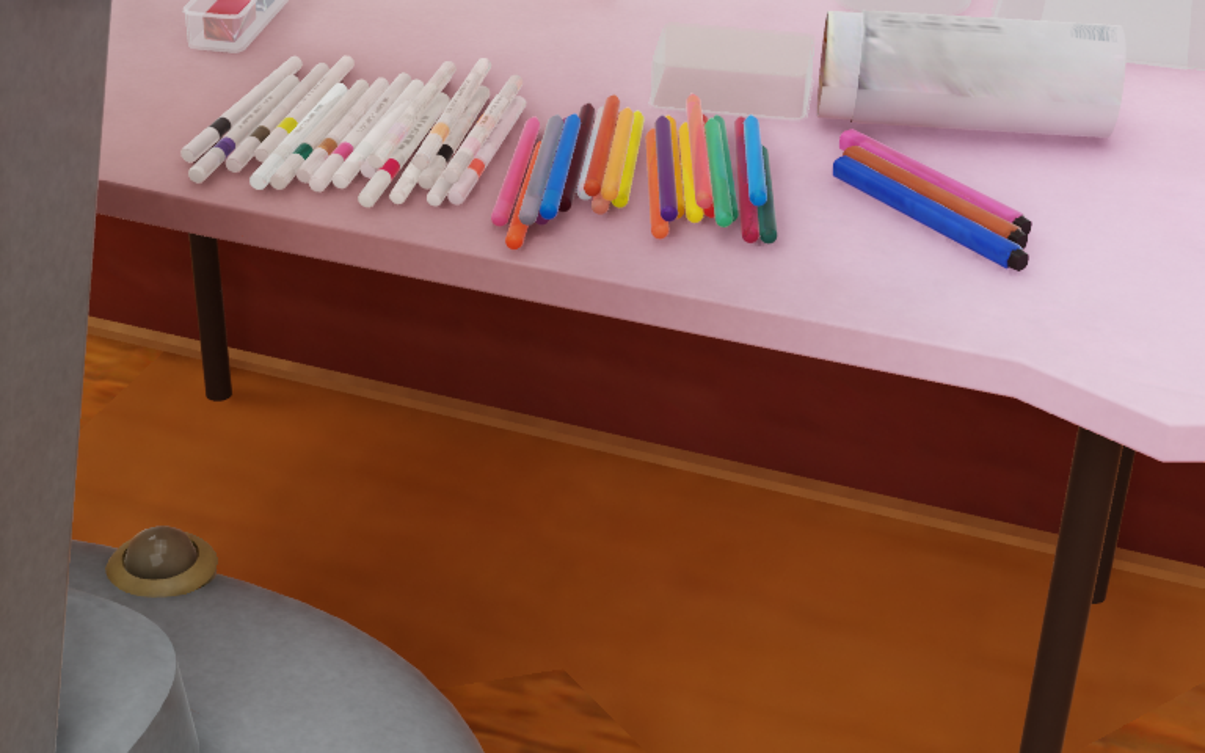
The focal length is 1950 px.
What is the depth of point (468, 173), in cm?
102.7
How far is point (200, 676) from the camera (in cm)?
104.5
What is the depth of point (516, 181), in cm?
102.3
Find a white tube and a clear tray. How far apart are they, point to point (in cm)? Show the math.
White tube: pixel (1022, 80), depth ≈ 106.5 cm
Clear tray: pixel (703, 65), depth ≈ 110.5 cm
Difference across the image ≈ 17.2 cm
Depth difference = 110.5 - 106.5 = 4.0 cm
Straight-line distance = √(difference across the image² + depth difference²) = √(17.2² + 4.0²) = 17.7 cm
